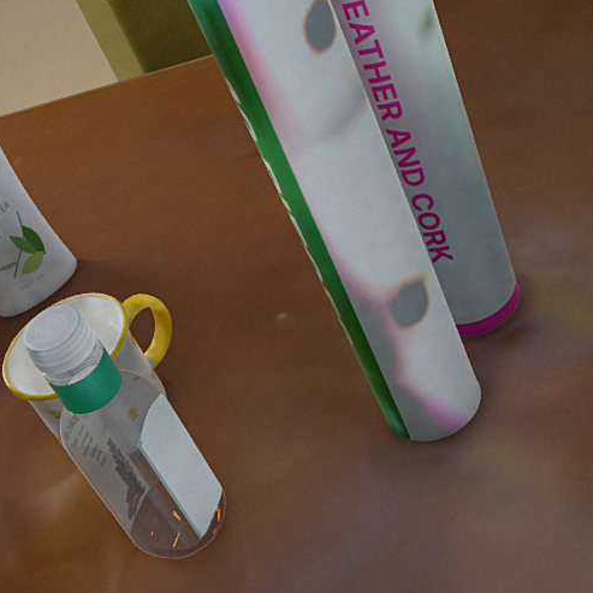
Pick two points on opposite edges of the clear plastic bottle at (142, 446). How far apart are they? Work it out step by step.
Real size: about 7.2 cm
Edges: (90, 483), (180, 420)
Size in the image = sqrt((180 - 90)^2 + (483 - 420)^2) = 110 px
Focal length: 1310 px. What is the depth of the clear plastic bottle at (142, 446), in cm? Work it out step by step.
Distance from the camera = focal length * real size / size in the image = 1310 * 7.2 / 110 = 85.7 cm
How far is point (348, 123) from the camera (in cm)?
71.5
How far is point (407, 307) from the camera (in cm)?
81.0
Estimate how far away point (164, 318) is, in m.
1.009
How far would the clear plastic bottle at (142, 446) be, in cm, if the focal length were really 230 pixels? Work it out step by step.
Distance from the camera = focal length * real size / size in the image = 230 * 7.2 / 110 = 15.1 cm
